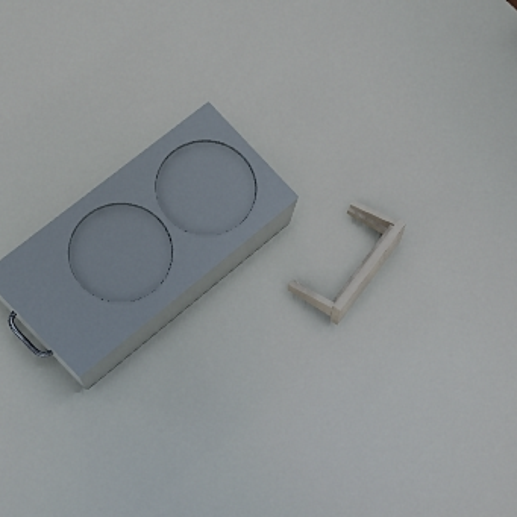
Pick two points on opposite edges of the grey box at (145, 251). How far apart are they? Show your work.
Actual size ≈ 13.0 cm
Edge pixels: (94, 189), (189, 304)
Size in the image = √((189 - 94)² + (304 - 189)²) = 149 px
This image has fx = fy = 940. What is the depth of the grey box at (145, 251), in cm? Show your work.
Depth = focal length × actual size / size in the image = 940 × 13.0 / 149 = 82.0 cm
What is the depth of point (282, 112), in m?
0.92
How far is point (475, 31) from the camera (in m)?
0.95
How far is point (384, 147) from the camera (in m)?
0.92
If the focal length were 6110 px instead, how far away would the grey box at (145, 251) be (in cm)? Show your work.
Depth = focal length × actual size / size in the image = 6110 × 13.0 / 149 = 533.1 cm
